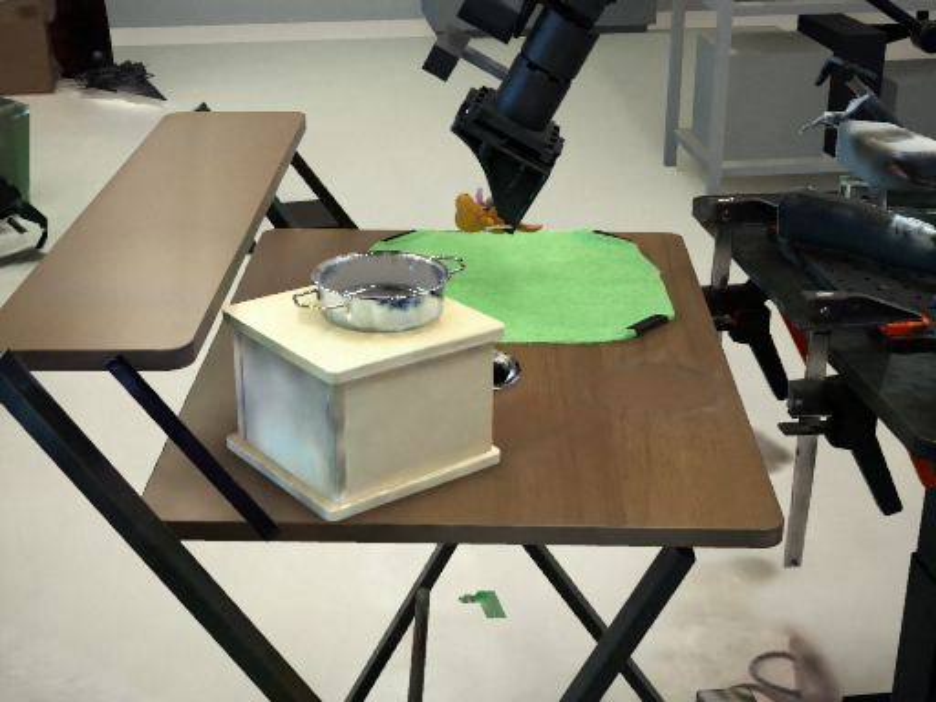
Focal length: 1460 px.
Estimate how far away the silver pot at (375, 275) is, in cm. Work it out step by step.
True size ≈ 10.2 cm
Opposite edges: (298, 292), (444, 292)
Apparent size = 444 - 298 = 146 px
Distance from the camera = focal length · true size / apparent size = 1460 · 10.2 / 146 = 102.0 cm
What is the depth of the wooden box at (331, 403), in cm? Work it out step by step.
True size ≈ 18.6 cm
Opposite edges: (237, 399), (491, 410)
Apparent size = √((491 - 237)² + (410 - 399)²) = 254 px
Distance from the camera = focal length · true size / apparent size = 1460 · 18.6 / 254 = 106.9 cm
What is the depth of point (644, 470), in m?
1.06
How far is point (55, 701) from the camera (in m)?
1.96
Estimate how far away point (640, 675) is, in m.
1.81
